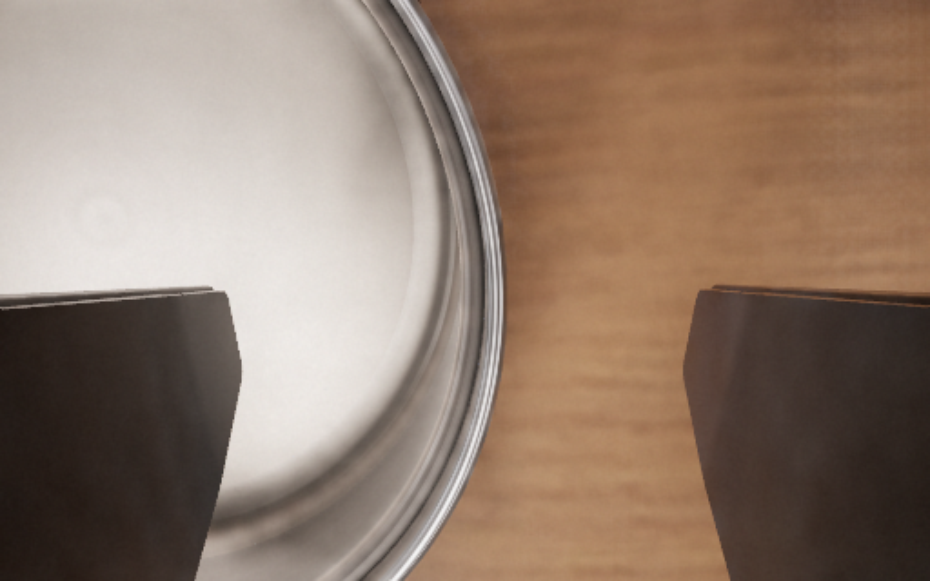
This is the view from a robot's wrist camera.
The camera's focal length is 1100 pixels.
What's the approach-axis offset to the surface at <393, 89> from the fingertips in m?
approx. 0.03 m
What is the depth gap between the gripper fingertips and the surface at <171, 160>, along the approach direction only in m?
approx. 0.03 m
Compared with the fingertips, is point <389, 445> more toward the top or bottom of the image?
bottom
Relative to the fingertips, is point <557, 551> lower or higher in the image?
lower
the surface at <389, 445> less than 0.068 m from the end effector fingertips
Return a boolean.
true
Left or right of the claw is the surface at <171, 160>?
left
